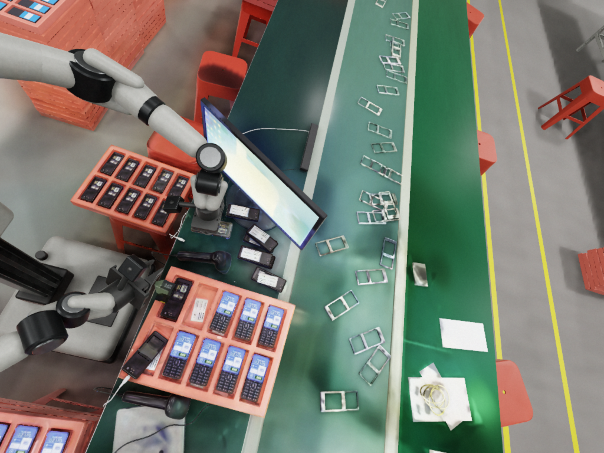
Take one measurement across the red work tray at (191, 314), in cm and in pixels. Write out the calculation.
Actual size ≈ 38.2 cm
Edge pixels: (144, 321), (280, 360)
Size in the image = √((280 - 144)² + (360 - 321)²) = 141 px
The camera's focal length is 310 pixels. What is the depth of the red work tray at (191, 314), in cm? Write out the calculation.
Distance = focal length · actual size / size in the image = 310 · 38.2 / 141 = 84.0 cm
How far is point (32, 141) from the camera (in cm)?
181.2
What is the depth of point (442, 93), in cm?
172.3
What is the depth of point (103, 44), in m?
1.793
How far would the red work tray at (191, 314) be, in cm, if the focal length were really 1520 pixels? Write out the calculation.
Distance = focal length · actual size / size in the image = 1520 · 38.2 / 141 = 411.8 cm
